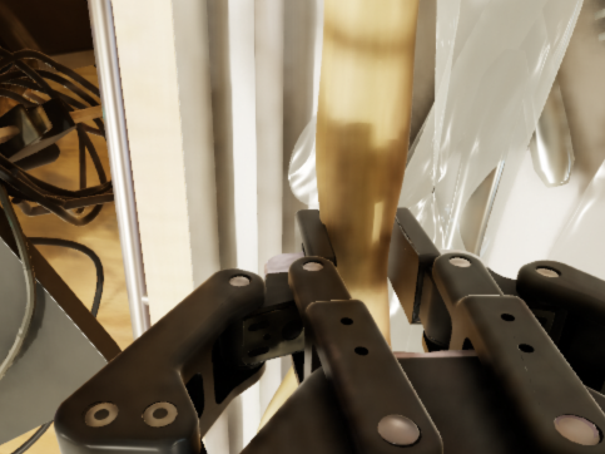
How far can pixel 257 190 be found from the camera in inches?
7.48

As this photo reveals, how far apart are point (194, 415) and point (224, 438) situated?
0.17 m

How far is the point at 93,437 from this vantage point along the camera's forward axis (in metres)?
0.08

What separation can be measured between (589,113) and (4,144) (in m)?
0.30

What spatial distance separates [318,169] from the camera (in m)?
0.15

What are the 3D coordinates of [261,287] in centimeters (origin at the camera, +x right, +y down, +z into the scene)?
(-1.0, 1.4, 11.9)

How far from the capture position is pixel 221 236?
199 mm

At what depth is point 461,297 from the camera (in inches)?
4.54

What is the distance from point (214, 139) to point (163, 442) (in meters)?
0.13

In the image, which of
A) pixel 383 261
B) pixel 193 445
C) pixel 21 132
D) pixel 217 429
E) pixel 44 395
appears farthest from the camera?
pixel 44 395

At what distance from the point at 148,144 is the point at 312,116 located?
0.306ft

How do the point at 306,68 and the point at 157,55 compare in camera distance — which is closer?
the point at 157,55

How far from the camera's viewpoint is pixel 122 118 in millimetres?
196

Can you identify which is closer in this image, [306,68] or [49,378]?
[306,68]

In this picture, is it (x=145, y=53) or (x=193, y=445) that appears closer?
(x=193, y=445)

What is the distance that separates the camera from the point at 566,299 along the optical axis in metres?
0.12

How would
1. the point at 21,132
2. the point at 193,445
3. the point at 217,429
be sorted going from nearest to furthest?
the point at 193,445
the point at 217,429
the point at 21,132

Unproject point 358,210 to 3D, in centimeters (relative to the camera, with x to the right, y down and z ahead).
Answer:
(1.6, -0.5, 15.1)

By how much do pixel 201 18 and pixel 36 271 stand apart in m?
0.19

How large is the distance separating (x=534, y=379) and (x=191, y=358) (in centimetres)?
6.0

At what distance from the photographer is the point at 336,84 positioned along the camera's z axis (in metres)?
0.14

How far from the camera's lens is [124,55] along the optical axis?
0.14m

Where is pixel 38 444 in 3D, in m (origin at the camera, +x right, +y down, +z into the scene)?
(-0.797, 0.656, 1.441)
